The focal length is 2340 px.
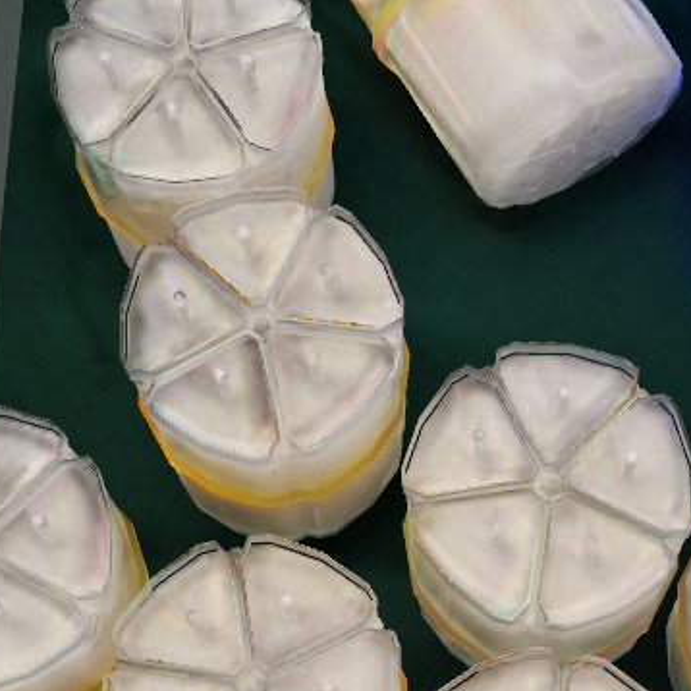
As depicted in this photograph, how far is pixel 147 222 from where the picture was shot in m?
0.35

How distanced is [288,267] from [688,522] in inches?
2.59

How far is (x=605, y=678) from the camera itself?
1.024ft

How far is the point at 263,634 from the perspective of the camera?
1.036ft

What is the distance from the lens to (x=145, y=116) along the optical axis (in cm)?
33.9

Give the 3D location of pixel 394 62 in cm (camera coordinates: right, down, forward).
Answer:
(0.8, -4.5, 37.7)

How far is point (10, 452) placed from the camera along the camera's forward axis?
0.33m

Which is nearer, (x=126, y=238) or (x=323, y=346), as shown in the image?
(x=323, y=346)

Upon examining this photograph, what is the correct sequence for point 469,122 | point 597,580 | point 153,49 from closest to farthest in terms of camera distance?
point 597,580
point 153,49
point 469,122

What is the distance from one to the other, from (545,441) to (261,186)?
0.06m

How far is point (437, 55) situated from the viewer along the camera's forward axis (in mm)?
365

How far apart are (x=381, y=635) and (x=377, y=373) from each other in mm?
37

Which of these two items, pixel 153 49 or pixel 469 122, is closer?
pixel 153 49

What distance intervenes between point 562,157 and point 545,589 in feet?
0.28

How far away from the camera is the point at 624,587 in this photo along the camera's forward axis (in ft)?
1.04

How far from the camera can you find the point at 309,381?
32.6cm

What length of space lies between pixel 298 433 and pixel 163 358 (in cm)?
2.2

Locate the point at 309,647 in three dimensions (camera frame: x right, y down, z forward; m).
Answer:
(-0.005, 0.040, 0.311)

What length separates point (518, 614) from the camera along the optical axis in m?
0.31

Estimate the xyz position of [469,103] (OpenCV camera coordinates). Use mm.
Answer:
(19, -37, 362)

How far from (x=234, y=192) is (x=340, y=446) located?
39 millimetres

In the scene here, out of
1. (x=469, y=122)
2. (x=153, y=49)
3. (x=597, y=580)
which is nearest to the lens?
(x=597, y=580)
